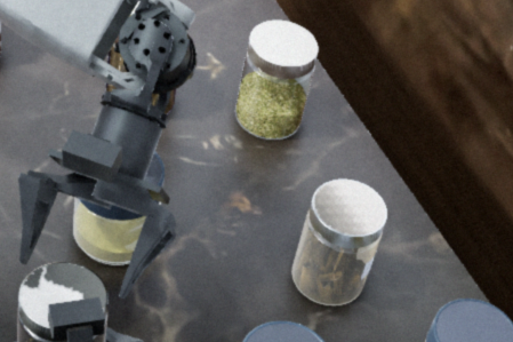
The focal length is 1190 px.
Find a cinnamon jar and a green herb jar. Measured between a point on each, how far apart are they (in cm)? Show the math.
Cinnamon jar: at (339, 278), depth ≈ 122.1 cm
Green herb jar: at (259, 109), depth ≈ 135.3 cm
Offset across the image ≈ 21.6 cm
Depth offset = 135.3 − 122.1 = 13.2 cm
Straight-line distance = √(offset across the image² + depth offset²) = √(21.6² + 13.2²) = 25.3 cm
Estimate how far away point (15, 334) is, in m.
1.153
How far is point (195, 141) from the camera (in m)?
1.362
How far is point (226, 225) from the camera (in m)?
1.296
